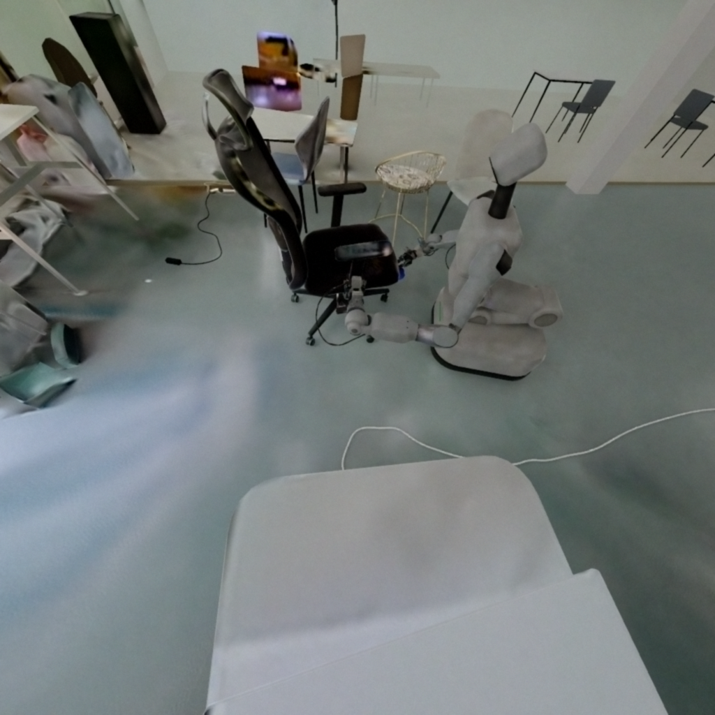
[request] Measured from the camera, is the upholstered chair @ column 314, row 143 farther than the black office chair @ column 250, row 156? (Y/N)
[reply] Y.
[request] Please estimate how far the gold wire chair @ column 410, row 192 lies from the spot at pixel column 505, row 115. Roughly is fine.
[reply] It comes to 0.8 m.
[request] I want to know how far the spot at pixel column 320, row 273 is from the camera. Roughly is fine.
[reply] The spot at pixel column 320, row 273 sits about 1.3 m away.
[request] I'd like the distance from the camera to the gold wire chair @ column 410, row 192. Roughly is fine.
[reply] That's 1.9 m.
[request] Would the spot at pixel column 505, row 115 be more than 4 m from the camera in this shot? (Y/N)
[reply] N.
